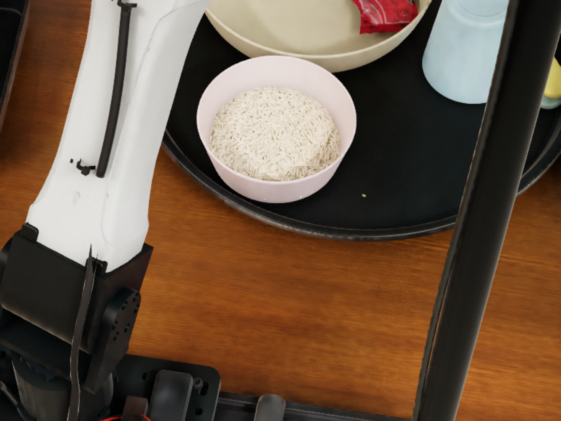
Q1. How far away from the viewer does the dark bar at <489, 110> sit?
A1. Close to 0.77 m.

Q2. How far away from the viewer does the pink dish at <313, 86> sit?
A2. Close to 1.29 m.

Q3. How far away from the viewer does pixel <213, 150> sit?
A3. Close to 1.26 m.

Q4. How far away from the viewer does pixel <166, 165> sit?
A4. Close to 1.28 m.

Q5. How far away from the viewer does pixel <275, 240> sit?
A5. Close to 1.25 m.

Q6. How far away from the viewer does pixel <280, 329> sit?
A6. Close to 1.21 m.

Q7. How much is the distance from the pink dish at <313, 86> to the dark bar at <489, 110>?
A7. They're about 0.53 m apart.

